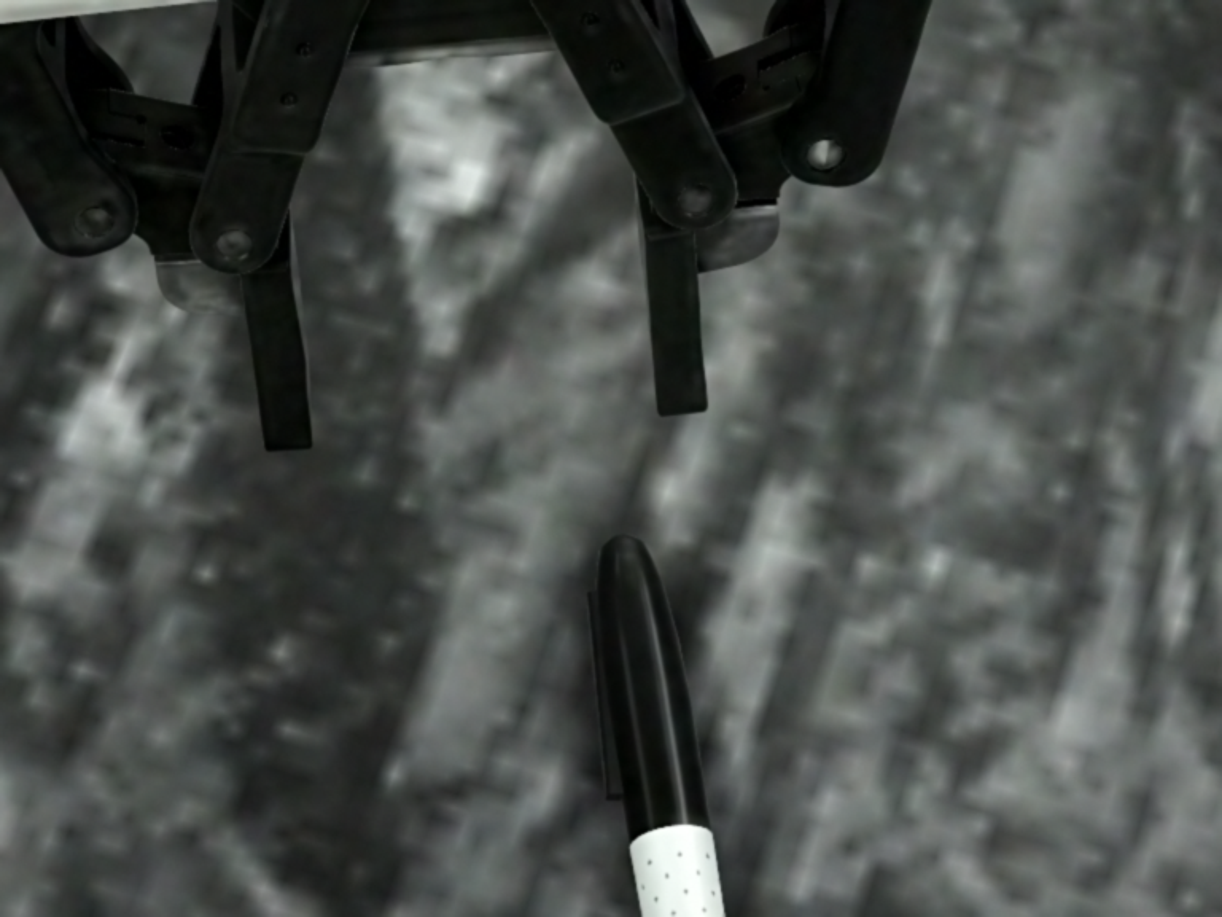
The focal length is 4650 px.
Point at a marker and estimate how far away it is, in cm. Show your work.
Pixel: (680, 870)
Opposite edges: (636, 880), (717, 868)
Size in the image = √((717 − 636)² + (880 − 868)²) = 82 px
Real size ≈ 1.2 cm
Distance = focal length × real size / size in the image = 4650 × 1.2 / 82 = 68.0 cm
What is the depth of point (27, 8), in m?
0.490
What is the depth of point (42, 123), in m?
0.611
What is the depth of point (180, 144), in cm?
63.3
